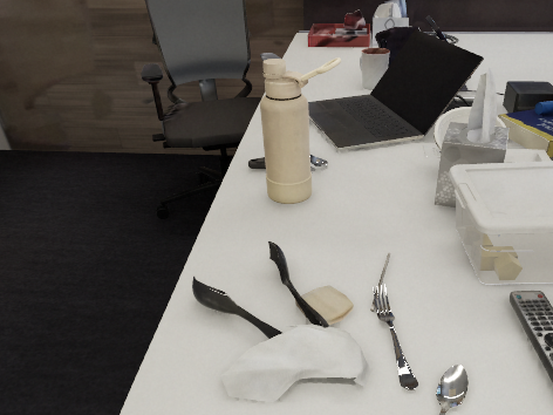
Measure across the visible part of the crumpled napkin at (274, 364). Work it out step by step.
Actual span ≈ 17.2 cm
Edges: (223, 373), (361, 350)
Apparent span = √((361 − 223)² + (373 − 350)²) = 140 px
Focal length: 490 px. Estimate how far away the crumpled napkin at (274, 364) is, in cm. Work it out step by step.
Distance = focal length × actual span ÷ apparent span = 490 × 17.2 ÷ 140 = 60.2 cm
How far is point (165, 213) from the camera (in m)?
2.366
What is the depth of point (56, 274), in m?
2.035
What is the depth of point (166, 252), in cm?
215.5
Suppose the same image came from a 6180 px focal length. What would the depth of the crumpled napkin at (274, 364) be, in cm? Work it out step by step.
Distance = focal length × actual span ÷ apparent span = 6180 × 17.2 ÷ 140 = 759.3 cm
